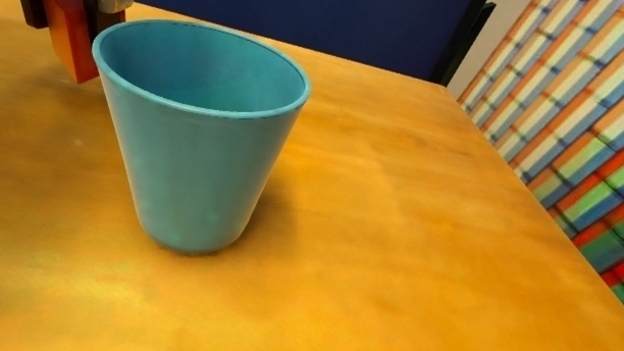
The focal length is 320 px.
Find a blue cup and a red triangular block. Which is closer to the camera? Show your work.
Blue cup: pixel (200, 161), depth ~ 10.9 cm
Red triangular block: pixel (74, 37), depth ~ 18.1 cm
Comparison: 10.9 < 18.1
Closer: blue cup
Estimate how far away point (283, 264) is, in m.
0.17
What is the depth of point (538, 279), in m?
0.21
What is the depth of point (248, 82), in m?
0.16
